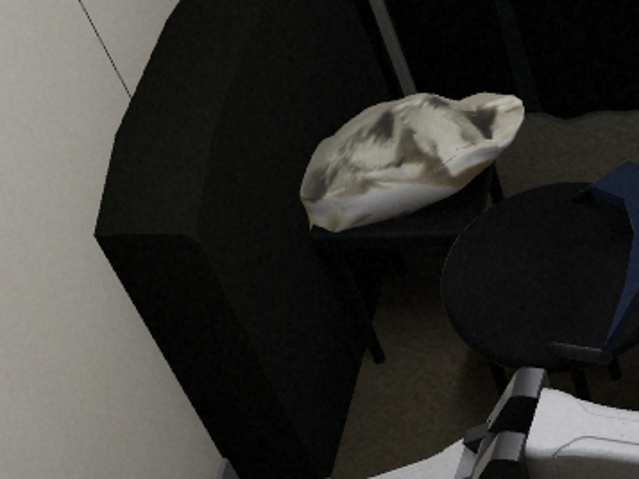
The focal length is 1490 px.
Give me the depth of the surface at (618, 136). about 3.09 m
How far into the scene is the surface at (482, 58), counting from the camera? about 3.08 m
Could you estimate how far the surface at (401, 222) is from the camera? about 2.56 m
